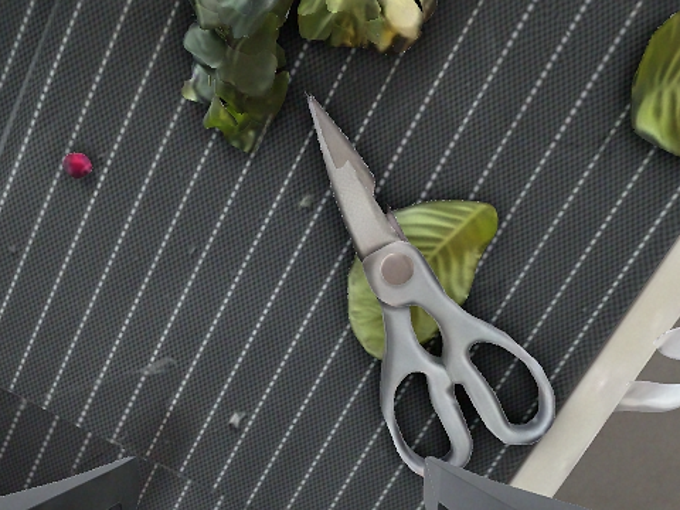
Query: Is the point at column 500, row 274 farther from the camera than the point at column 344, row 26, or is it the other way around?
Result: the point at column 500, row 274
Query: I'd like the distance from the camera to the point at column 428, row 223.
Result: about 234 millimetres
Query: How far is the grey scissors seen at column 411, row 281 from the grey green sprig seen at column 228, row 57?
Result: about 126 millimetres
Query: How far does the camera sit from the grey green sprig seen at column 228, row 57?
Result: about 204 millimetres
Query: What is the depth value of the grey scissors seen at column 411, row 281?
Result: about 224 millimetres
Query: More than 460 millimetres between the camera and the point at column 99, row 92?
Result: no
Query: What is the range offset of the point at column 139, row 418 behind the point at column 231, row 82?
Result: about 42 millimetres
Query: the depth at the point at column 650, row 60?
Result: about 220 millimetres
